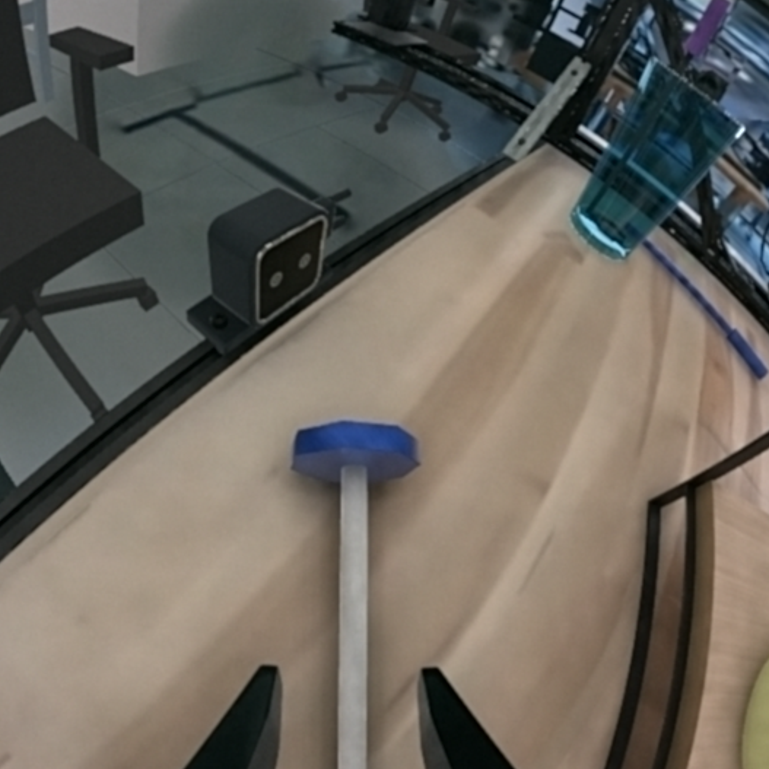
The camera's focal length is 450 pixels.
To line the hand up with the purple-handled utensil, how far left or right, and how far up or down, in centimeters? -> right 25.3 centimetres; up 28.2 centimetres
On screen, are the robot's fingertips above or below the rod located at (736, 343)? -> below
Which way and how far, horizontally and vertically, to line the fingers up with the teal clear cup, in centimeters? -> right 21.5 centimetres; up 16.5 centimetres
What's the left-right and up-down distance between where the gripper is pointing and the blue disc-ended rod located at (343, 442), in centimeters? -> left 0.2 centimetres; up 3.2 centimetres
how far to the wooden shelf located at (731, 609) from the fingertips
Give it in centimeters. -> approx. 17.8 centimetres
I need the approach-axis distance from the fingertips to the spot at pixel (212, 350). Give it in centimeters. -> approx. 12.6 centimetres
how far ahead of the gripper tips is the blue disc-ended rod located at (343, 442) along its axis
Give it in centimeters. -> approx. 6.2 centimetres
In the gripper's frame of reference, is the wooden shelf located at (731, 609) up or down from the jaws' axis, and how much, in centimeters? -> down 4.8 centimetres
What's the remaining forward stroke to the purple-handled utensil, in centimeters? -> approx. 17.1 centimetres
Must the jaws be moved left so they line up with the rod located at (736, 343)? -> no
